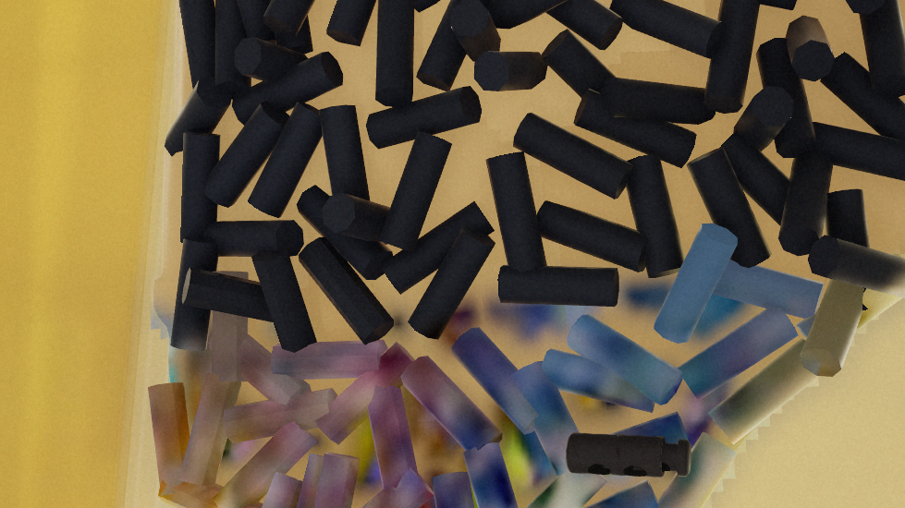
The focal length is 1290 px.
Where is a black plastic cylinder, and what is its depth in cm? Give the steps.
Position in the image: (598, 448)
Edge pixels: (565, 452), (691, 458)
Size in pixels = √((691 − 565)² + (458 − 452)²) = 126 px
Physical size ≈ 2.4 cm
Distance = focal length × physical size / size in pixels = 1290 × 2.4 / 126 = 24.6 cm
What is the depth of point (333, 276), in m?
0.266
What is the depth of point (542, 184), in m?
0.264
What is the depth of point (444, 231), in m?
0.263
